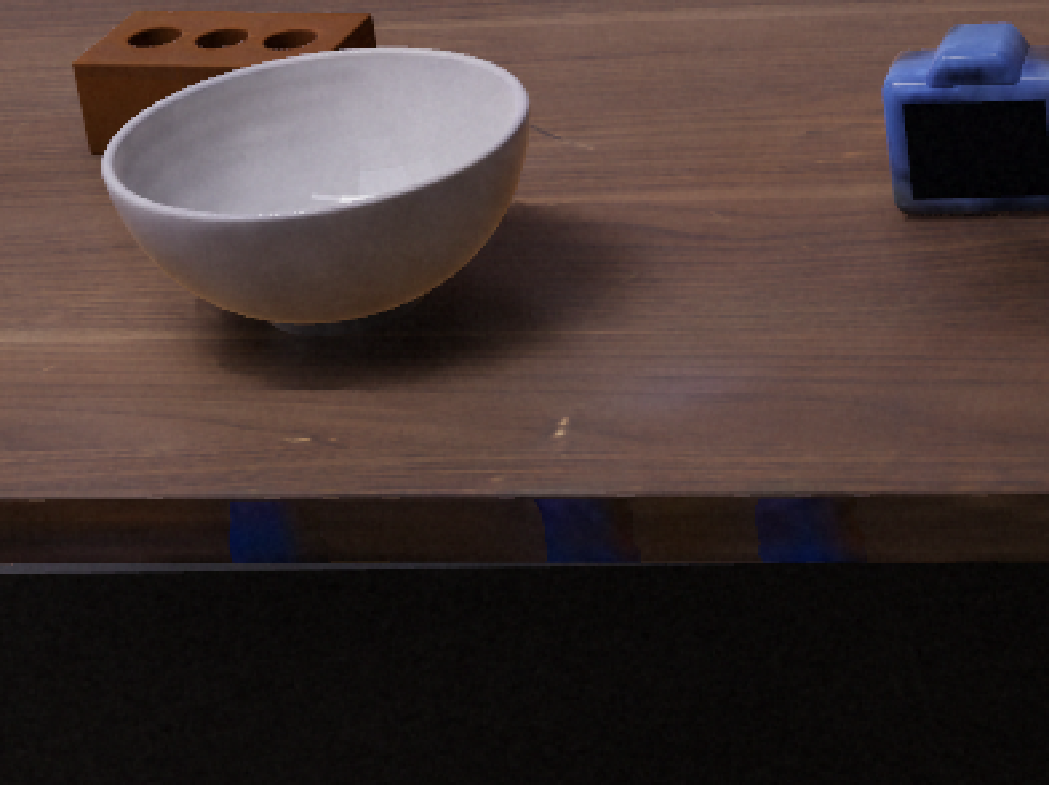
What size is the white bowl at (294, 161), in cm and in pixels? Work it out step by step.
True size ≈ 13.0 cm
Edge pixels: (131, 233), (525, 154)
Apparent size = √((525 − 131)² + (233 − 154)²) = 402 px
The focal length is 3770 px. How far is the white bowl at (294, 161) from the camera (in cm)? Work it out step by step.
Depth = focal length × true size ÷ apparent size = 3770 × 13.0 ÷ 402 = 121.9 cm
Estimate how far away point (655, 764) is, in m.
2.626
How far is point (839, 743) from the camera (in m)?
2.625
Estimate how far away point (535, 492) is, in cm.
114.2
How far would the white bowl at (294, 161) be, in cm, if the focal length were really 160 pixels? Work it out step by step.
Depth = focal length × true size ÷ apparent size = 160 × 13.0 ÷ 402 = 5.2 cm
